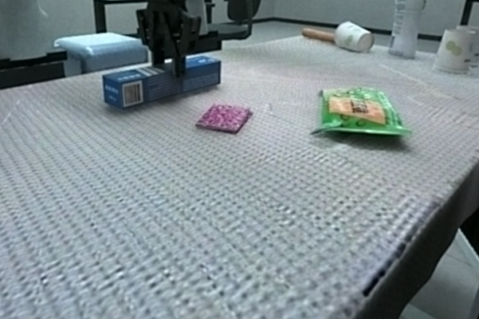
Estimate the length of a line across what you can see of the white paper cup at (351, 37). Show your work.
Physical size ≈ 10.4 cm
Opposite edges: (336, 30), (371, 47)
Apparent size = sqrt((371 - 336)^2 + (47 - 30)^2) = 39 px
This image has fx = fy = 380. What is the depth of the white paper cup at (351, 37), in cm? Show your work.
Depth = focal length * physical size / apparent size = 380 * 10.4 / 39 = 101.3 cm
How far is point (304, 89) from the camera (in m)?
0.672
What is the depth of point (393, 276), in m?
0.276
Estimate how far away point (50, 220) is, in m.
0.313
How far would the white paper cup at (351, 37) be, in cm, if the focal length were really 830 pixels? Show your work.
Depth = focal length * physical size / apparent size = 830 * 10.4 / 39 = 221.3 cm
